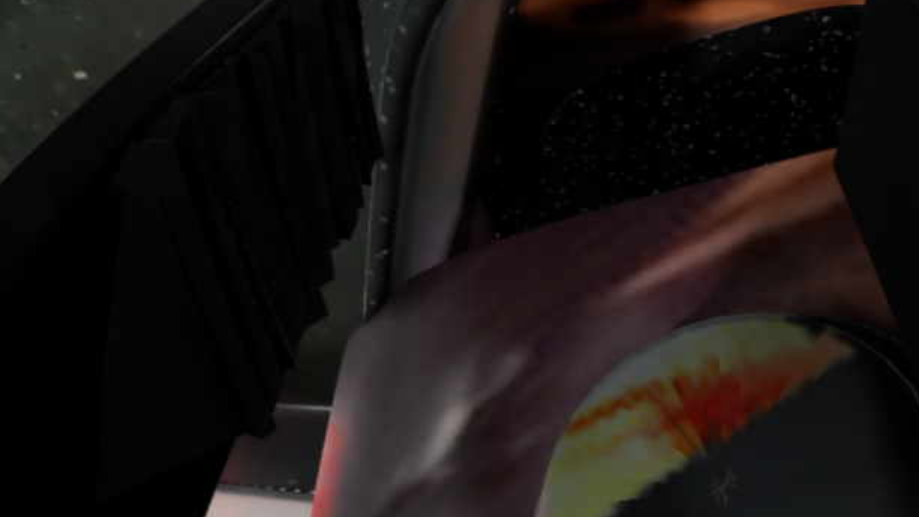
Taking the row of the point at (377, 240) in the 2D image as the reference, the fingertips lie above it.
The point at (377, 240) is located 0.084 meters from the end effector's fingertips.
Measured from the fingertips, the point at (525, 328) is 0.065 meters away.
